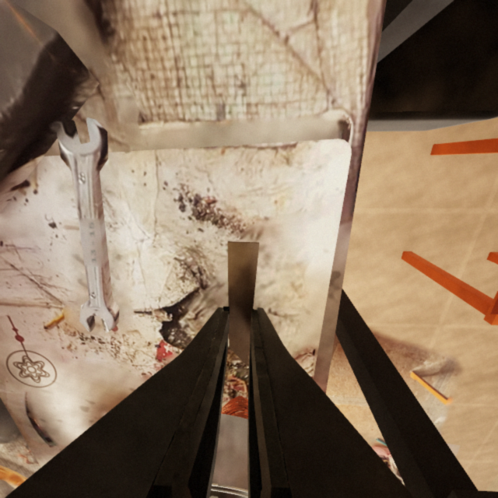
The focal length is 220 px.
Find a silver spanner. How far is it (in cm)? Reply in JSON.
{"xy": [92, 233], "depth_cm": 10.8}
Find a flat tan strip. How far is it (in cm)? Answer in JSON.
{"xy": [238, 250], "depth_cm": 8.3}
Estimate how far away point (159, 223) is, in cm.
10.9
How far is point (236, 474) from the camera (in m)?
0.100
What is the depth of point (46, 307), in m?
0.131
